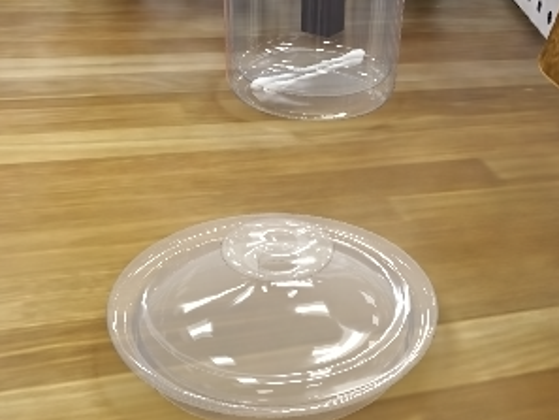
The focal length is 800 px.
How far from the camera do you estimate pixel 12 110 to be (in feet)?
1.242

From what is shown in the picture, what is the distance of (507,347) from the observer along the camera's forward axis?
0.234 meters

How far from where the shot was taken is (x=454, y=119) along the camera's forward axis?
38.3 cm

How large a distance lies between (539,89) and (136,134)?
0.214 metres

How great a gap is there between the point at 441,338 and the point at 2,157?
19.6 cm

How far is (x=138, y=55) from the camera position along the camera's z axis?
1.463 feet

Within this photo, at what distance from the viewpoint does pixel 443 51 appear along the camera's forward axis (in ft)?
1.544

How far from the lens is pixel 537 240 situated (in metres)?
0.288

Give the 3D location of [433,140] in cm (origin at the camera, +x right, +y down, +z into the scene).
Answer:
(7.1, -3.2, 36.2)

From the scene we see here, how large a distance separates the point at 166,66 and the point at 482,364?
0.265 meters

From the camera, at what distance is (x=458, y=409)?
0.695ft

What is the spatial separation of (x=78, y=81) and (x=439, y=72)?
0.620 ft

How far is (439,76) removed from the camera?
1.425 feet

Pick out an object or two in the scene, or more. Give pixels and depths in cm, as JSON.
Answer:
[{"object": "clear lid", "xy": [283, 311], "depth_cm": 21.9}]

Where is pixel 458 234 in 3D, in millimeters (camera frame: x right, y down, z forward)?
(66, 9, 291)
